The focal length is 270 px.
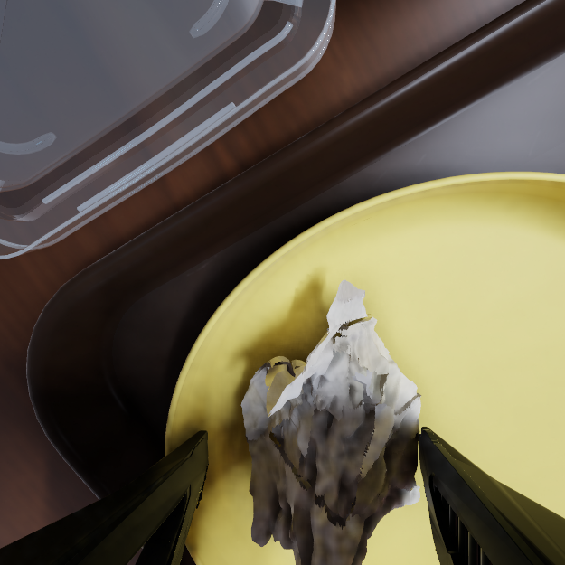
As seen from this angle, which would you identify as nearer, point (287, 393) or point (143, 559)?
point (287, 393)

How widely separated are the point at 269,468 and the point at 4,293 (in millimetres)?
115

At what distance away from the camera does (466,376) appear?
9.8cm

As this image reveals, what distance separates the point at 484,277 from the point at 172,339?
0.364ft

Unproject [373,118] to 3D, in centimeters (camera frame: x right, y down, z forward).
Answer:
(2.4, -4.2, 5.8)

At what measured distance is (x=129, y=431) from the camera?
0.437ft

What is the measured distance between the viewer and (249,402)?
106 mm

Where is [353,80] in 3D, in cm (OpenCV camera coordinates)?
(2.3, -6.3, 6.9)

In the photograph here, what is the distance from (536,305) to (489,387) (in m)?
0.034

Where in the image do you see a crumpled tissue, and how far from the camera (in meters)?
(326, 441), 0.096 meters

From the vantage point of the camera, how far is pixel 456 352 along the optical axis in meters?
0.094

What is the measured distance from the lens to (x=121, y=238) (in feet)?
0.352

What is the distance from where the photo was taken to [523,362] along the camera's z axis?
91mm

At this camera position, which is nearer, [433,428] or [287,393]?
[287,393]

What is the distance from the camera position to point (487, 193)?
63 mm

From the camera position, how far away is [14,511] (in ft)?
0.578

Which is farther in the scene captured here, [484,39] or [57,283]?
[57,283]

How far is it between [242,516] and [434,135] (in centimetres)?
15.4
